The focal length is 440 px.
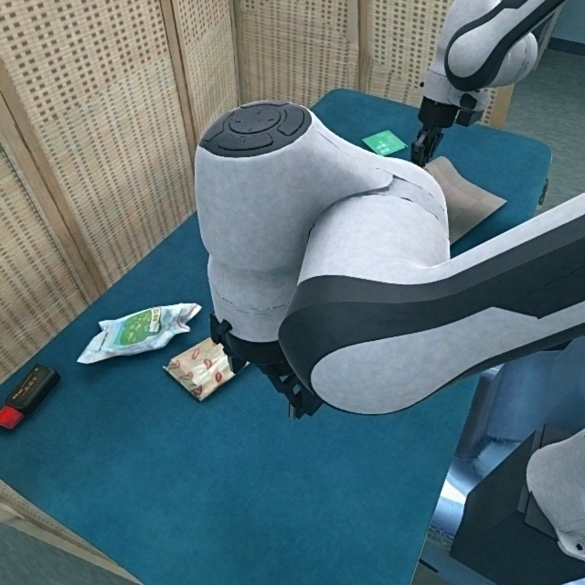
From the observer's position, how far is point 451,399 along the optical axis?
74.9 cm

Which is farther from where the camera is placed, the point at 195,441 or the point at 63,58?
the point at 63,58

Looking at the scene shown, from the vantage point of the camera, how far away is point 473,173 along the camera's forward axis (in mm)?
1177

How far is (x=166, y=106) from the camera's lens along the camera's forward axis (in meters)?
1.227

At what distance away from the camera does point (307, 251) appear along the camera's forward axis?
0.284 m

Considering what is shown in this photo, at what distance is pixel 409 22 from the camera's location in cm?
131.5

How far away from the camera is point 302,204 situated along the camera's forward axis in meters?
0.279

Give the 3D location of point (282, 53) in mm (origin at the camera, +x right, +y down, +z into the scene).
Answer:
(-35, -865, 1596)

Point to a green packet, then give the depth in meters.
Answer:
(379,146), 1.240 meters

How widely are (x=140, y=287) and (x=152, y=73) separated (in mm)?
604

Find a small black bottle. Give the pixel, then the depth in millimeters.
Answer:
(43, 376), 731 millimeters

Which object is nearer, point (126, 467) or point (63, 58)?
point (126, 467)

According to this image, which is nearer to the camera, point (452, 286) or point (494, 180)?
point (452, 286)

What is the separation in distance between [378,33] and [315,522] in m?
1.392

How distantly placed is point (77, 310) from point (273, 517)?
0.881m

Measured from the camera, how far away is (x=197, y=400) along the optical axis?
2.431 ft

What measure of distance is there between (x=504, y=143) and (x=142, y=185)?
104.8cm

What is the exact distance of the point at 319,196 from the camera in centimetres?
28.1

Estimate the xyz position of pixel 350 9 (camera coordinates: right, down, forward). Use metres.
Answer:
(0.180, -0.879, 1.372)
